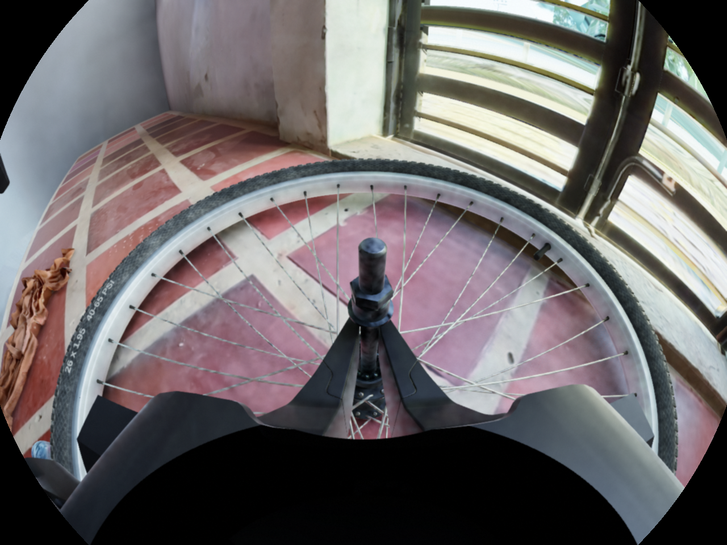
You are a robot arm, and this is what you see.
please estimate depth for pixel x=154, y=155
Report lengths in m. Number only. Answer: 0.660
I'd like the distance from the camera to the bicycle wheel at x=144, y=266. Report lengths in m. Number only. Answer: 0.234
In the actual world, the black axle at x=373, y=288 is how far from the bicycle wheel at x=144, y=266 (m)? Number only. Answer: 0.292
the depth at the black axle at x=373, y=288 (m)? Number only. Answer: 0.091
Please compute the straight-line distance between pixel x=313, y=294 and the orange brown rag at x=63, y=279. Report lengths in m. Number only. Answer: 0.500
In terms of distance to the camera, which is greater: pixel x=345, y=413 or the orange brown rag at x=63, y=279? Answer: orange brown rag at x=63, y=279
